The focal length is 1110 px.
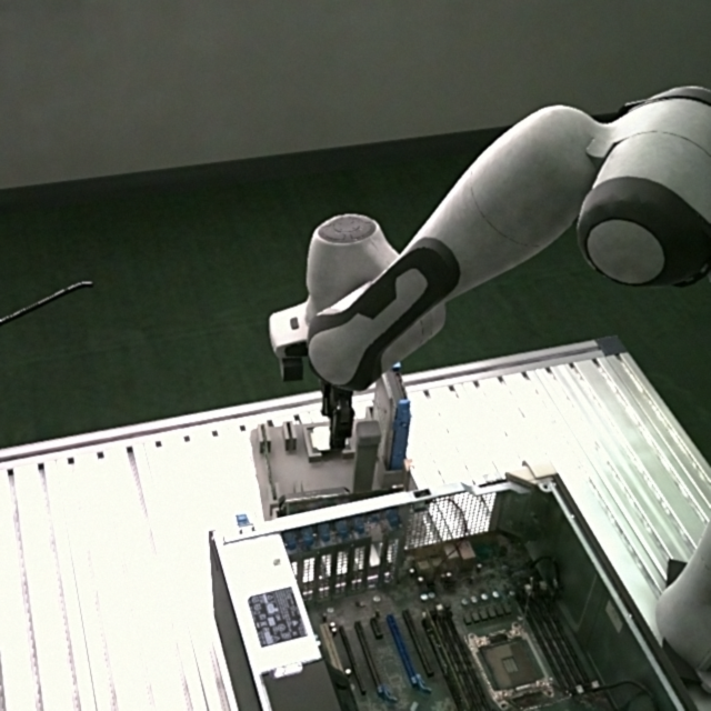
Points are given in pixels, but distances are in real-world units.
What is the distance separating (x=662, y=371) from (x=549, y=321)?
1.098 ft

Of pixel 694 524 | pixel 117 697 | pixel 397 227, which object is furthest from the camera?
pixel 397 227

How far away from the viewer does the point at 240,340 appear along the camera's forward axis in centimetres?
293.6

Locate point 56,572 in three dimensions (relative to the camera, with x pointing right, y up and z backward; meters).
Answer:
(-0.376, -0.273, -1.389)

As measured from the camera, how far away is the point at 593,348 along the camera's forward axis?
1740 mm

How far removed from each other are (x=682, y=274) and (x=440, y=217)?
25.9 cm

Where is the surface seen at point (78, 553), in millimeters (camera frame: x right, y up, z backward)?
(-350, -250, -1397)

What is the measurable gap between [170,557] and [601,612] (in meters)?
0.536

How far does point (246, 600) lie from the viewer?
1160 millimetres

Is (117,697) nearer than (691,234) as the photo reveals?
No

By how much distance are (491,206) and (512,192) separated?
1.18 inches

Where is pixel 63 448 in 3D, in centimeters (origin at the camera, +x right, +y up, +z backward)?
(-40.5, -12.9, -153.6)

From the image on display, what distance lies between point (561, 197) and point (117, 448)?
78.4 cm

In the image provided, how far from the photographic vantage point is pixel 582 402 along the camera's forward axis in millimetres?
1646

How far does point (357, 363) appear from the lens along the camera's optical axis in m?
1.205

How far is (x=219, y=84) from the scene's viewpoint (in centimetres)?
323.1

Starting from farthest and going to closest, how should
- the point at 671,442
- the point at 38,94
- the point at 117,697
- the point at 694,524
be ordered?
the point at 38,94 > the point at 671,442 > the point at 694,524 > the point at 117,697

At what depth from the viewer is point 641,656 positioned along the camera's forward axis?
3.828 feet

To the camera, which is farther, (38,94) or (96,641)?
(38,94)

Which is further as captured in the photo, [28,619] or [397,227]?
[397,227]

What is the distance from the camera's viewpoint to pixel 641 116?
1.001 meters

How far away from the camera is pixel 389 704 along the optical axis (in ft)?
4.072

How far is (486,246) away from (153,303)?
2.064 metres
